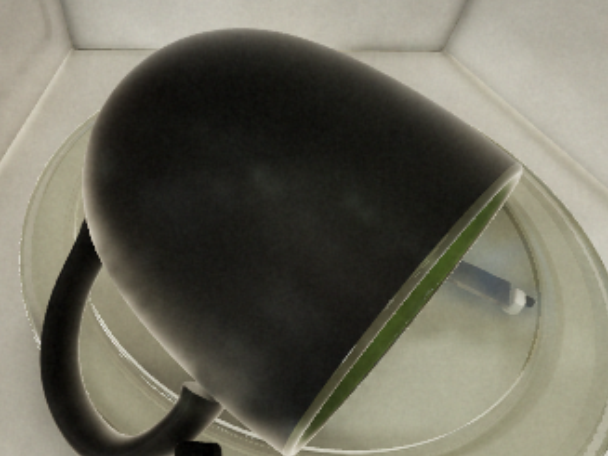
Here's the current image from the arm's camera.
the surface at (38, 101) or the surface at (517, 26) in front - The surface at (38, 101)
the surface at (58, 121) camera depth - 7.6 inches
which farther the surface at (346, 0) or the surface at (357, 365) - The surface at (346, 0)
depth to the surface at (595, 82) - 9.7 inches
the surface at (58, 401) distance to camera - 3.7 inches
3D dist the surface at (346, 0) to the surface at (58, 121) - 10.0 inches
